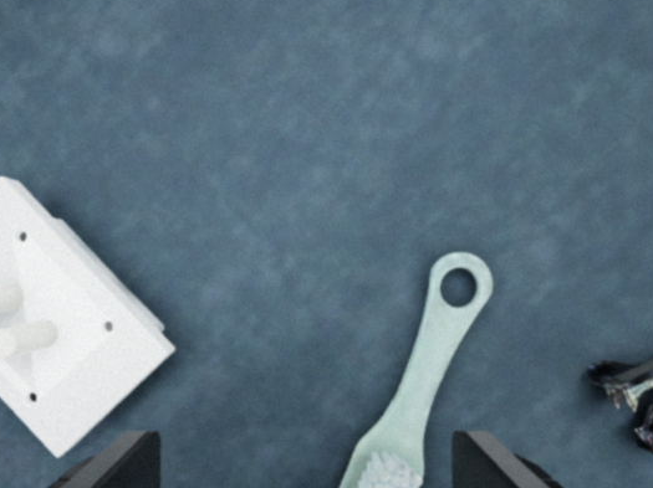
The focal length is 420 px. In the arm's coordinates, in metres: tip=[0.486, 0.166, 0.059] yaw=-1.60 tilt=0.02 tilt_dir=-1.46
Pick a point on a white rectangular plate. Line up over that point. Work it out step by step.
White rectangular plate: pixel (31, 281)
Going straight down, the gripper lands at: (304, 365)
Gap right in the image ≈ -0.108 m
Gap up in the image ≈ 0.041 m
Image right, in the arm's axes = (cos(yaw), sin(yaw)) = (cos(-1.60), sin(-1.60)) = (-0.029, -1.000)
Image up, in the arm's axes = (-sin(yaw), cos(yaw)) = (1.000, -0.029)
Move = gap right × image right + gap up × image up = -0.108 × (-0.029, -1.000) + 0.041 × (1.000, -0.029) = (0.044, 0.107) m
Target = tip + move = (0.486, 0.166) + (0.044, 0.107) = (0.530, 0.273) m
Length of the move = √(0.044² + 0.107²) = 0.116 m
Lined up before the move (within 0.02 m)? 0.116 ≥ 0.02, so no
